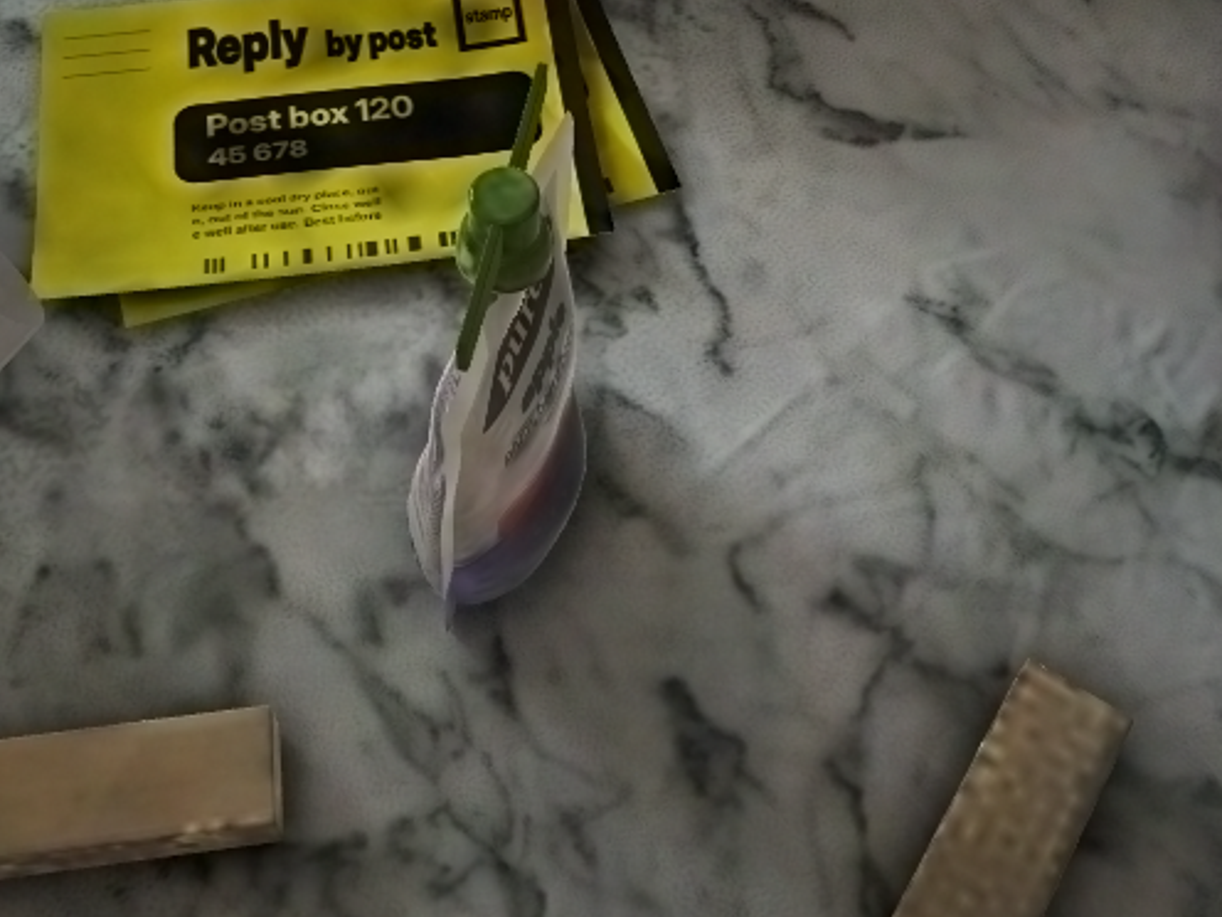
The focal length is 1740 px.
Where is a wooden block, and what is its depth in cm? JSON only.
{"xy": [1038, 790], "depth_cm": 36.8}
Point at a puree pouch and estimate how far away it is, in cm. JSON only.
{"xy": [526, 422], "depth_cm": 35.6}
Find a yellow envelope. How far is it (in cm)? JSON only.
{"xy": [646, 168], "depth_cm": 47.6}
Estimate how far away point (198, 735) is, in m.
0.37
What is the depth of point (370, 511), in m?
0.42
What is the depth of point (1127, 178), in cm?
48.0
